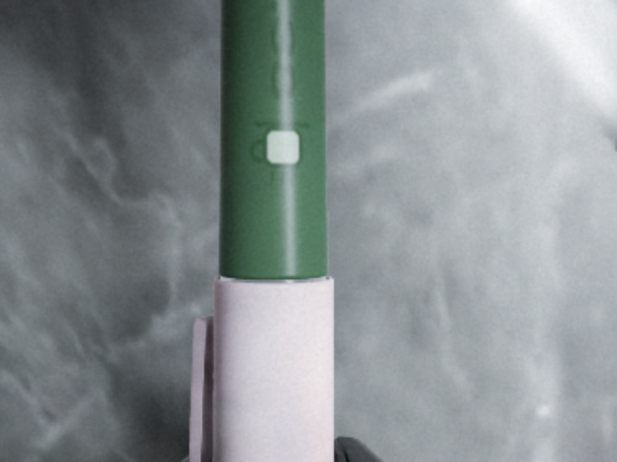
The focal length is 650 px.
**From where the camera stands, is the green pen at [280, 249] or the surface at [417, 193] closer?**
The green pen at [280, 249] is closer to the camera.

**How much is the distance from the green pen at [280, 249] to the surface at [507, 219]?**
Approximately 2.8 inches.

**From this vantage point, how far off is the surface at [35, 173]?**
The surface at [35, 173] sits about 4.7 inches away.

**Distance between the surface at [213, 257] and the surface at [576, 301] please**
Approximately 2.7 inches.

